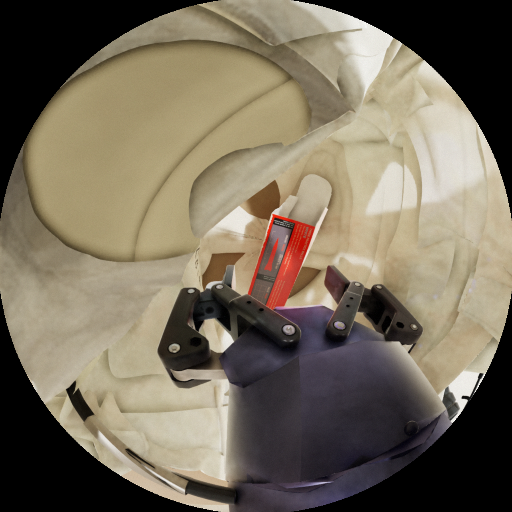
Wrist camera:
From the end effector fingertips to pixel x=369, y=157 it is 15.4 centimetres.
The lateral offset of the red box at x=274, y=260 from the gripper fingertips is 0.5 centimetres left.
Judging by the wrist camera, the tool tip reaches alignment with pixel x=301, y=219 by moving up.
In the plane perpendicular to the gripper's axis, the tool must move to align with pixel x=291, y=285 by 1.4 centimetres right and 2.2 centimetres down.
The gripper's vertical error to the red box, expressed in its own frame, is 0.6 centimetres up.
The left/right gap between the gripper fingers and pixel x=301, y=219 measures 3.0 centimetres right.
